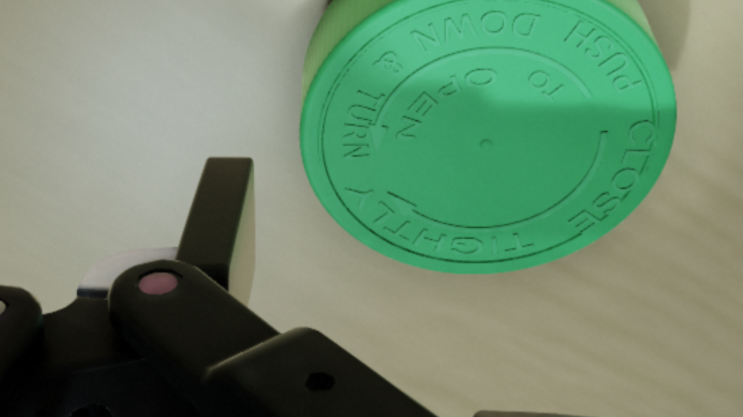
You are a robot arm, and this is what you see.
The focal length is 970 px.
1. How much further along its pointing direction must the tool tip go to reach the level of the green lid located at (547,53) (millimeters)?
About 8 mm.
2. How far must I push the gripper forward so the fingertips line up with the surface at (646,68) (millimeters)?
About 8 mm.
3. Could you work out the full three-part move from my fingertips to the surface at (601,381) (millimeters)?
39 mm right, 80 mm down, 53 mm forward.
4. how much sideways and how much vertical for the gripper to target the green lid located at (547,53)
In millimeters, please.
7 mm right, 22 mm up.
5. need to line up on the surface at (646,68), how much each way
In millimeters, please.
25 mm right, 19 mm up.
